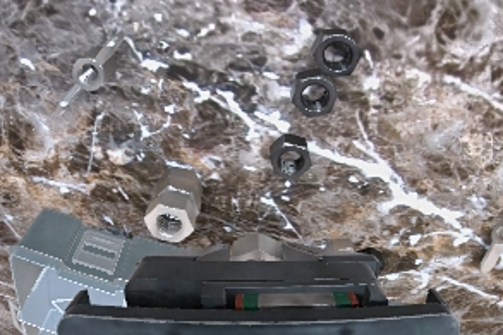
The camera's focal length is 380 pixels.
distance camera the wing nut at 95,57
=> about 15.9 cm
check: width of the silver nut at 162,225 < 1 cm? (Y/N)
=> N
